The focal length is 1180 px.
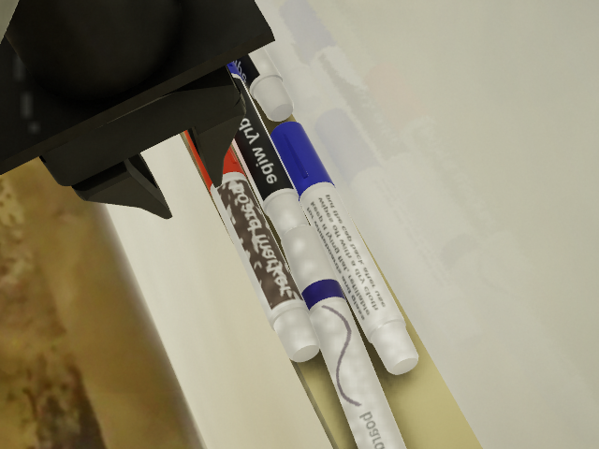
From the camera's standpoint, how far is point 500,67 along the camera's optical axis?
37.2 cm

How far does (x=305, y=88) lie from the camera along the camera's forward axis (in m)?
0.557

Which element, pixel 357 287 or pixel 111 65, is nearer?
pixel 111 65

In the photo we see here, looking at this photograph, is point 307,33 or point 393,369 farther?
point 307,33

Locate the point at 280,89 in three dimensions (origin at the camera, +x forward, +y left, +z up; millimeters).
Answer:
(577, 9, 66)

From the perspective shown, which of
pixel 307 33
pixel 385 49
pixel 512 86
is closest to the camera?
pixel 512 86

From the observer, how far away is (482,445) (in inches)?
18.84

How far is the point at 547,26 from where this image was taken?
33.8 centimetres

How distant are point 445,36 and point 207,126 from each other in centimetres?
8.8

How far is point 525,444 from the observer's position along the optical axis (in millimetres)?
438

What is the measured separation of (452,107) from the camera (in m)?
0.413

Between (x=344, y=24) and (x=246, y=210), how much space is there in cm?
9.6

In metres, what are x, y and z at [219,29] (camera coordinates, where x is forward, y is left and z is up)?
(0.396, 0.027, 0.065)

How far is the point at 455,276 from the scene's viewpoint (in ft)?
1.490

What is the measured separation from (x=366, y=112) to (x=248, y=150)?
8.0cm

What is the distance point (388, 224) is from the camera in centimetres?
50.6

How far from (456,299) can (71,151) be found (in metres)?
0.161
